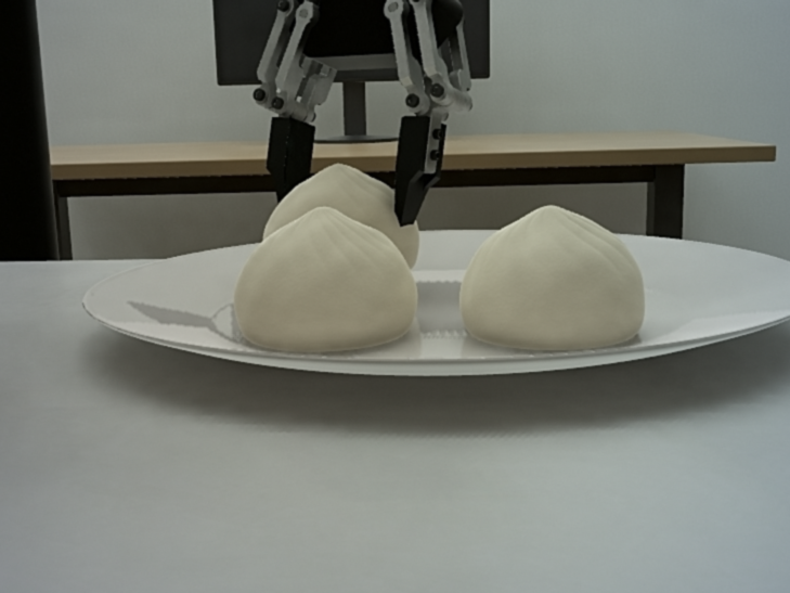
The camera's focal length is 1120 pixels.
1. The white steamed baozi near (557, 284) width? A rough figure will do.
7 cm.
2. From where this photo was taken, how far away is the white steamed baozi near (557, 284)? A rough figure will do.
41 cm.
